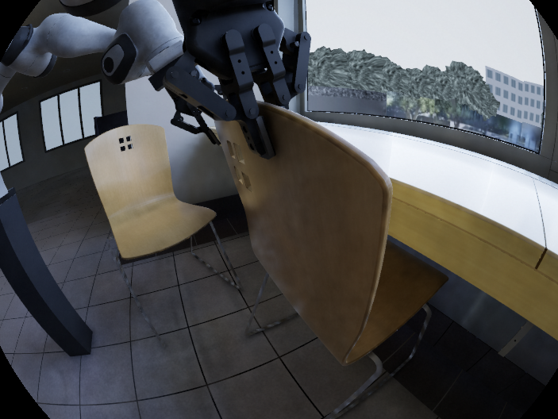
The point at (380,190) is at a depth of 11 centimetres.
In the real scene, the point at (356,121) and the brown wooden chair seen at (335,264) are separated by 121 centimetres, point to point.
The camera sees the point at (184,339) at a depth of 77 centimetres.
